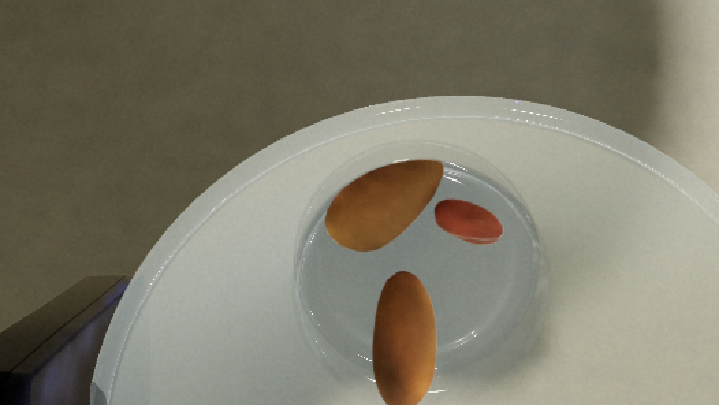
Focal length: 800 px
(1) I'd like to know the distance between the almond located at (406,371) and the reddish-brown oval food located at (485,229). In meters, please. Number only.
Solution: 0.029
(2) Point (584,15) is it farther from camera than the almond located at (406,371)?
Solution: Yes
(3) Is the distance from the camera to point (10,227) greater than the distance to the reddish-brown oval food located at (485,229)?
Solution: Yes
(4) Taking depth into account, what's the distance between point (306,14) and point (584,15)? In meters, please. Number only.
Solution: 0.070
